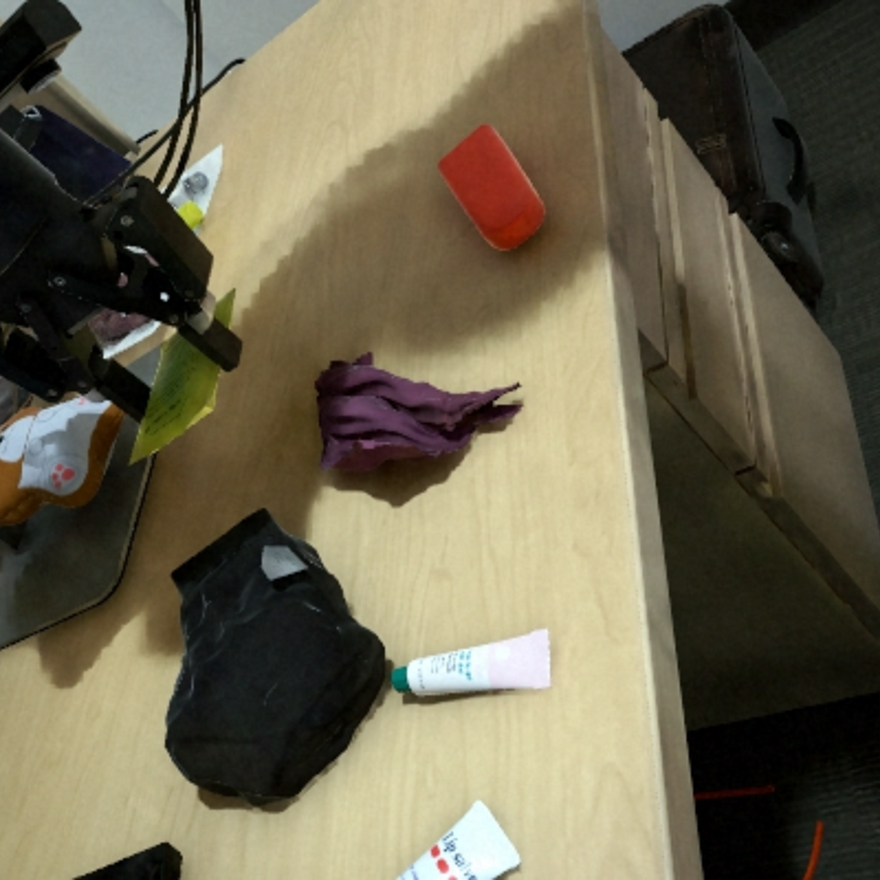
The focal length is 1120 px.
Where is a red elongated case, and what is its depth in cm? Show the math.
Position in the image: (507, 203)
Endpoints: (464, 209), (523, 170)
Size in pixels = sqrt((523 - 464)**2 + (209 - 170)**2) = 71 px
Physical size ~ 4.0 cm
Distance from the camera = focal length * physical size / size in pixels = 1120 * 4.0 / 71 = 63.1 cm
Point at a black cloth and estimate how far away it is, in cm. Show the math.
Position in the image: (289, 672)
Endpoints: (165, 733), (345, 602)
Size in pixels = sqrt((345 - 165)**2 + (733 - 602)**2) = 223 px
Physical size ~ 10.4 cm
Distance from the camera = focal length * physical size / size in pixels = 1120 * 10.4 / 223 = 52.2 cm
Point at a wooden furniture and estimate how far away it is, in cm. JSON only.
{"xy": [801, 476], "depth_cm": 100.0}
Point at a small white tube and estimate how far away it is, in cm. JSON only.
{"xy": [518, 667], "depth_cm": 44.5}
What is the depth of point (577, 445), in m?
0.503
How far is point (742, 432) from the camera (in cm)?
91.8
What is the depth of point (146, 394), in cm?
61.1
